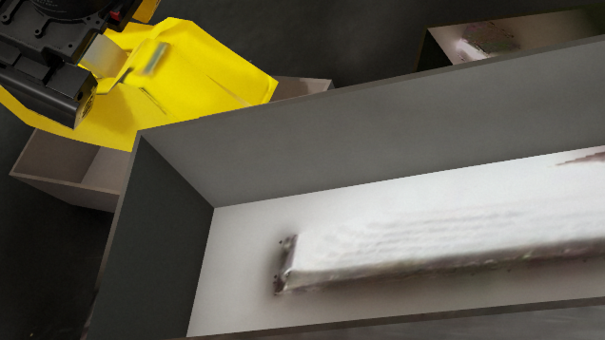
Operator: What depth does the camera see pixel column 197, row 138 at?
Robot: approx. 50.7 centimetres
Operator: Is it the case that pixel column 190, row 279 is closer to the camera than pixel column 61, row 314?
Robot: yes
Operator: What's the camera depth reading for pixel column 301, row 185?
Robot: approx. 51.4 centimetres
